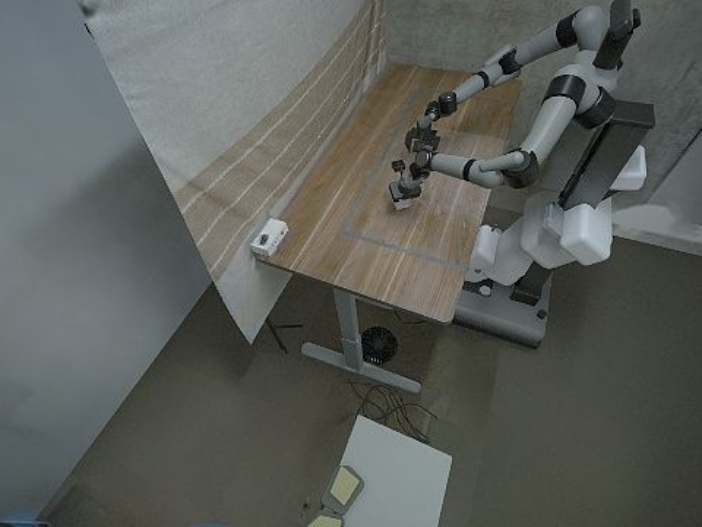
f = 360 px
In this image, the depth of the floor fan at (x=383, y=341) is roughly 1.93 m.
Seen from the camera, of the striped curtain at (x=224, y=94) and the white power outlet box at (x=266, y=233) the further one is the white power outlet box.
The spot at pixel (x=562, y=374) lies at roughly 1.86 m from the camera.
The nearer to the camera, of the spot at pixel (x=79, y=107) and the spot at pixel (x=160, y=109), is the spot at pixel (x=160, y=109).
